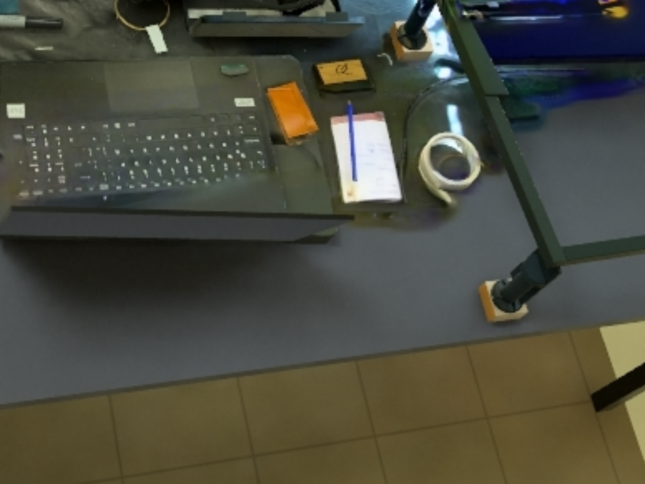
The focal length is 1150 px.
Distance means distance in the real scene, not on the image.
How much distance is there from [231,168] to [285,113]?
12.8 centimetres

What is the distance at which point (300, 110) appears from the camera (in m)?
1.657

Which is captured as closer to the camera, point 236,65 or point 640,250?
point 640,250

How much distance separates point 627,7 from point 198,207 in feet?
2.347

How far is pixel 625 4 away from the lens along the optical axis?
1720 mm

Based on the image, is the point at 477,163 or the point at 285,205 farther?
the point at 477,163

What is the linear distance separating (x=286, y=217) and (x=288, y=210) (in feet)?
0.861

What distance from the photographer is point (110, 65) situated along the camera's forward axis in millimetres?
1596

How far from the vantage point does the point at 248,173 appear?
62.53 inches

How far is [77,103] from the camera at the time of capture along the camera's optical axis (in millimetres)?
1557

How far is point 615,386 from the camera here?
245.5cm

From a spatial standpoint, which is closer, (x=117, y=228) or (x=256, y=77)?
(x=117, y=228)

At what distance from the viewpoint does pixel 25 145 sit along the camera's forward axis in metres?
1.511

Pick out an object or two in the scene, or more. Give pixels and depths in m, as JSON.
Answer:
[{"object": "white paper notepad", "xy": [384, 183], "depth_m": 1.679}, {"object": "flat grey case", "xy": [320, 27], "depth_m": 1.687}, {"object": "black laptop stand", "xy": [301, 177], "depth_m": 1.621}]

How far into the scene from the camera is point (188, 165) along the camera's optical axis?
5.142 ft

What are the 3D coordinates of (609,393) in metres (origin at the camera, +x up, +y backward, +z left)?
(-0.320, -2.480, -0.608)

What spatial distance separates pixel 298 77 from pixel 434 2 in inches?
8.99

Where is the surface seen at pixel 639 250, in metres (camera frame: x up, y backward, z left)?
(-0.011, -1.545, -0.422)
